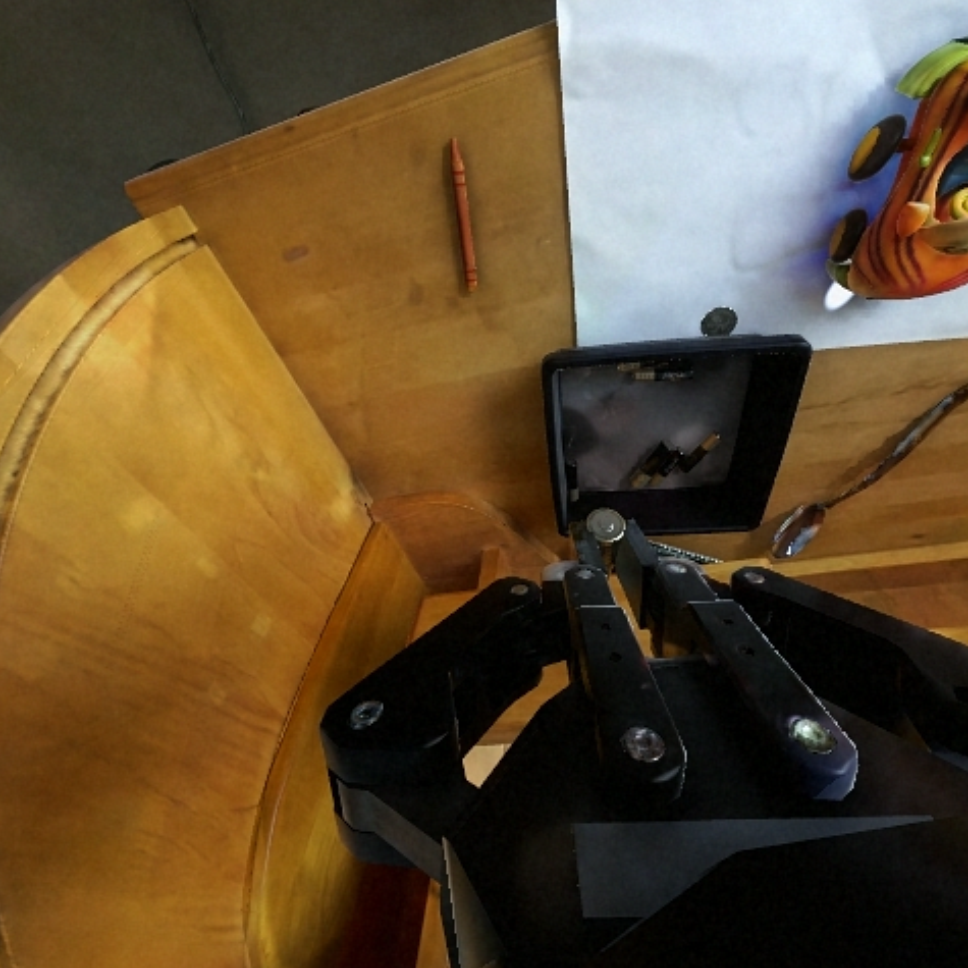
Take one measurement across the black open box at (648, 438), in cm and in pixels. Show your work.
Actual size ≈ 17.3 cm
Edge pixels: (546, 445), (792, 429)
Size in pixels = √((792 − 546)² + (445 − 429)²) = 247 px
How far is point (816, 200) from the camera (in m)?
0.271
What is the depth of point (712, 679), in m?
0.087
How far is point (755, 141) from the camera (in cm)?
25.7
